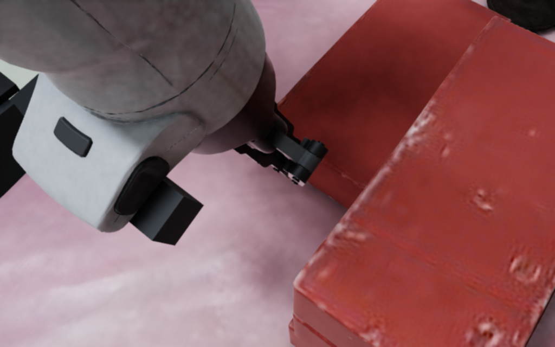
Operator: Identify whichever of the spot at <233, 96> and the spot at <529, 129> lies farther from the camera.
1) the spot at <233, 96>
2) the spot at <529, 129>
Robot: 2)
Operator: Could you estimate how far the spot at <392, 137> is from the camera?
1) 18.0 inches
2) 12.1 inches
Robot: 1)
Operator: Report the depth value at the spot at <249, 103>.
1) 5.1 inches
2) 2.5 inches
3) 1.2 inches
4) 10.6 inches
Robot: 4)
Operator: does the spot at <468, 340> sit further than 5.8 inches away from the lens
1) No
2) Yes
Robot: 2)
